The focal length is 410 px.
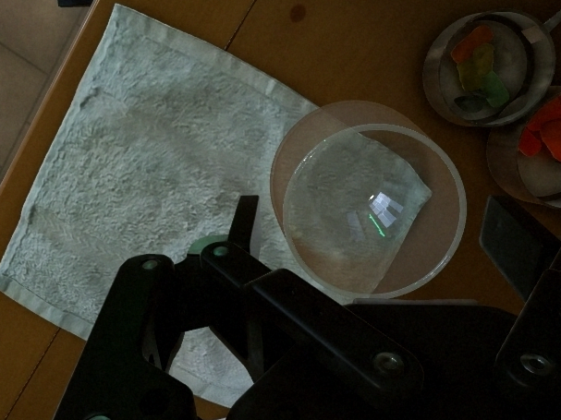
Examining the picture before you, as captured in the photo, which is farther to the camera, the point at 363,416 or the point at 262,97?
the point at 262,97

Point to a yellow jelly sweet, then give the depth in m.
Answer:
[485,50], 0.228 m

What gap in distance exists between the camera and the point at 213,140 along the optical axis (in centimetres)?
26.2

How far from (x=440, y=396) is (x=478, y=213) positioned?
221 millimetres

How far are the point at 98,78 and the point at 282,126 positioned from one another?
0.390ft

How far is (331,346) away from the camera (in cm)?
7.7

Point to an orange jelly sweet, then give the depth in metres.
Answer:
(460,48), 0.235 metres

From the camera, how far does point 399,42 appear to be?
24.6 cm

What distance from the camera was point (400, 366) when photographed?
71mm

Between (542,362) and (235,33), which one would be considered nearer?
(542,362)

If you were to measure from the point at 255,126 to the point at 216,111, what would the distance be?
2.6 cm

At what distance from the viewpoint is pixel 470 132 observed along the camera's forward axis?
25.6cm

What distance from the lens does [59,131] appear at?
0.863 feet

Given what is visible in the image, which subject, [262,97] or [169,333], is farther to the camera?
[262,97]

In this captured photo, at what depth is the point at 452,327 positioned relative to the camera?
90 mm

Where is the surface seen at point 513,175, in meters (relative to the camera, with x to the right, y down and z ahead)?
(0.134, -0.020, 0.235)

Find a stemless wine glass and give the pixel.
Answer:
(364,213)

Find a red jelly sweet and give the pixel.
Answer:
(556,112)

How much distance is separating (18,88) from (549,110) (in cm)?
128.3

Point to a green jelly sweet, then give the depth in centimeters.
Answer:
(498,94), 24.0 centimeters

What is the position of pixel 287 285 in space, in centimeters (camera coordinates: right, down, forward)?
(0.2, 1.7, 9.3)

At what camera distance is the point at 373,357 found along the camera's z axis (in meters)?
0.075
